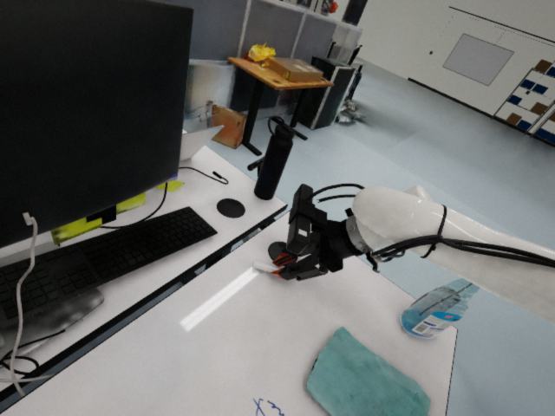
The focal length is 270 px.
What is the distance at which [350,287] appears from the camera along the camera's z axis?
776mm

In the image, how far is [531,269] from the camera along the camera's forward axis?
0.35m

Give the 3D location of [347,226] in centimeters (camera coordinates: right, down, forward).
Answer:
(14.2, 3.8, 55.9)

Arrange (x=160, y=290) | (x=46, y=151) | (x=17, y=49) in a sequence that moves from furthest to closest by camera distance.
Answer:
(x=160, y=290) → (x=46, y=151) → (x=17, y=49)

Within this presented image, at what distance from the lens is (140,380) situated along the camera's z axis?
0.47m

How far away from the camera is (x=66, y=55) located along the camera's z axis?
0.34 m

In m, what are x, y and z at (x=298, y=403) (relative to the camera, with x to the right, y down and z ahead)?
(0.040, 0.370, 0.518)

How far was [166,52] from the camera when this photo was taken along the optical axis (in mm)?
457

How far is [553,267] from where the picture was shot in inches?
13.05

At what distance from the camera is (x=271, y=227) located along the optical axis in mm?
865

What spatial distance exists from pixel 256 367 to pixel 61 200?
0.46 metres

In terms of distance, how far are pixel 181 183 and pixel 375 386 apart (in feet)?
2.44

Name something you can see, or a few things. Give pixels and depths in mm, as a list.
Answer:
- black round disc (236, 209): 864 mm
- spray bottle (416, 322): 682 mm
- silver laptop (198, 137): 812 mm
- black keyboard (81, 270): 547 mm
- black water bottle (275, 160): 847 mm

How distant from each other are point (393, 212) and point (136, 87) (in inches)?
17.66

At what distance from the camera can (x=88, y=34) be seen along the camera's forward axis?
0.35 m

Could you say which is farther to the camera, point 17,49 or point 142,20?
point 142,20

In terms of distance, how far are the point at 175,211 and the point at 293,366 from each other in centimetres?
49.5

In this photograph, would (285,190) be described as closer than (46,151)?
No
